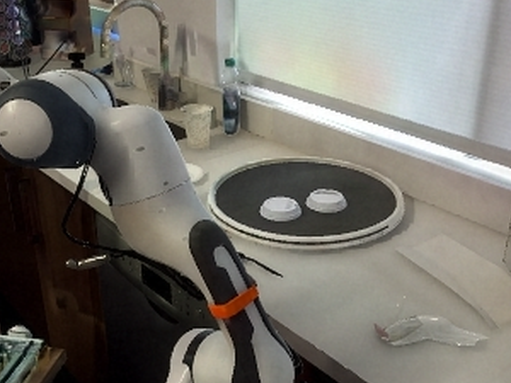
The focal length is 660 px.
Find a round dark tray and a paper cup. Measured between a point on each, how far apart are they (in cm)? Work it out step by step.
Round dark tray: pixel (365, 201), depth ≈ 152.1 cm
Paper cup: pixel (193, 128), depth ≈ 187.3 cm
Gap in the image plane ≈ 46.7 cm
Depth gap = 187.3 − 152.1 = 35.2 cm
Straight-line distance = √(gap in the image plane² + depth gap²) = √(46.7² + 35.2²) = 58.5 cm
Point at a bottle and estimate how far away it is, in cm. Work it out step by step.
Position in the image: (234, 111)
Opposite edges: (230, 58), (230, 134)
Apparent size = 134 − 58 = 76 px
Real size ≈ 22.5 cm
Depth = focal length × real size / apparent size = 660 × 22.5 / 76 = 195.4 cm
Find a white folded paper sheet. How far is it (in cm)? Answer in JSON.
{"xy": [435, 257], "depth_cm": 133.6}
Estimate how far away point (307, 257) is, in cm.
134.4
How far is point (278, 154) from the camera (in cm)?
186.4
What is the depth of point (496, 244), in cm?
138.6
